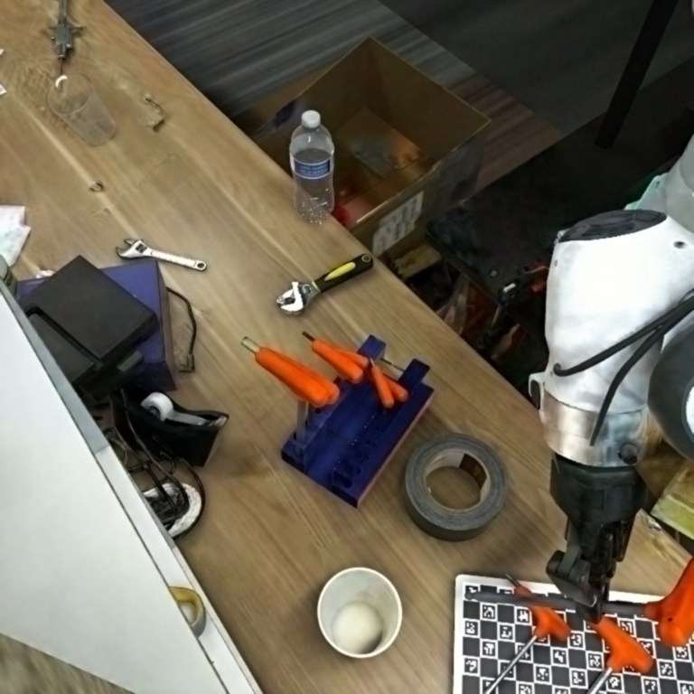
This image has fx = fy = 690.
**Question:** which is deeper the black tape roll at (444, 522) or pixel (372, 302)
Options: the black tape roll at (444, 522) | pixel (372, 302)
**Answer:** pixel (372, 302)

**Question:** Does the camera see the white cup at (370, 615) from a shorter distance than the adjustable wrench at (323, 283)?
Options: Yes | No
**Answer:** Yes

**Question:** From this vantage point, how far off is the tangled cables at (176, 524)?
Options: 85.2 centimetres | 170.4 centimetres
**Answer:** 85.2 centimetres

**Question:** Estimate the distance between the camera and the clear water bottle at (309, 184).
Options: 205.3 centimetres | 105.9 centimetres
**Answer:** 105.9 centimetres

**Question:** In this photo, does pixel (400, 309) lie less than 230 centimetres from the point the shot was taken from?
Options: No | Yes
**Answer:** Yes

